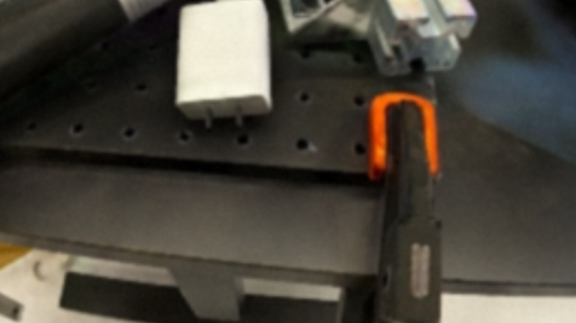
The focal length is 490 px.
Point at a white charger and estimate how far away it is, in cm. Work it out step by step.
Location: (211, 43)
Opposite edges: (179, 49), (270, 49)
Span in pixels = 270 − 179 = 91 px
True span ≈ 3.8 cm
Depth = focal length × true span ÷ span in pixels = 490 × 3.8 ÷ 91 = 20.5 cm
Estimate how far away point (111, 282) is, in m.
0.837
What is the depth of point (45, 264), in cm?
94.2
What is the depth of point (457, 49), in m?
0.212
